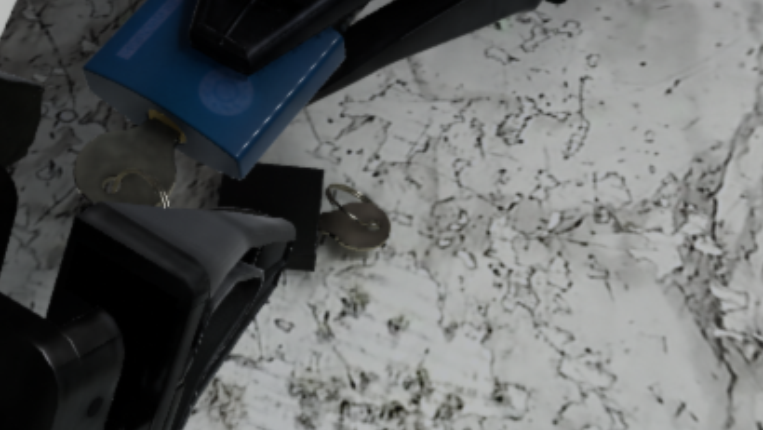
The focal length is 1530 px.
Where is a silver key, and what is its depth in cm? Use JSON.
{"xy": [153, 187], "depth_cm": 27.7}
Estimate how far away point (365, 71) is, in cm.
31.9
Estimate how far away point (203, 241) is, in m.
0.220
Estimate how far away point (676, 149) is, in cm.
48.7
